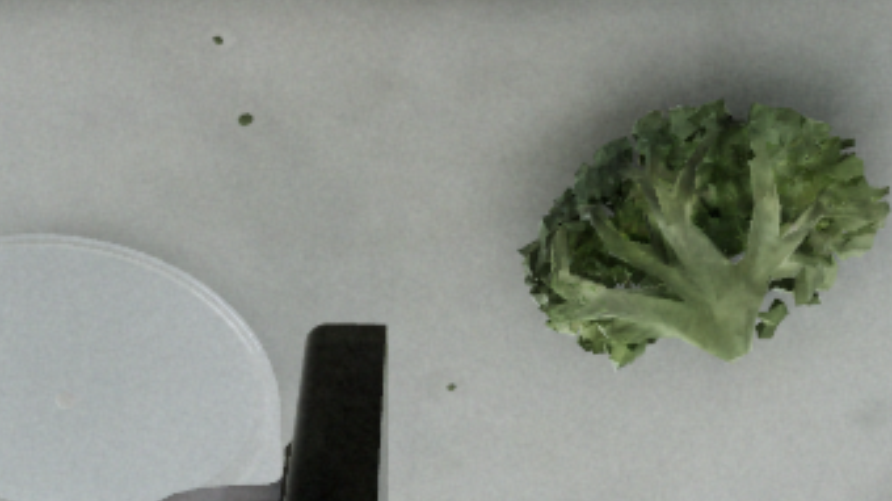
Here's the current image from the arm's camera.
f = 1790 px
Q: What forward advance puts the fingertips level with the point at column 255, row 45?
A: About 5.1 cm.
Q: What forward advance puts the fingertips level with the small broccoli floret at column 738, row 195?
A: About 3.9 cm.
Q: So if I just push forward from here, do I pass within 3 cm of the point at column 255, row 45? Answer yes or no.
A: No.
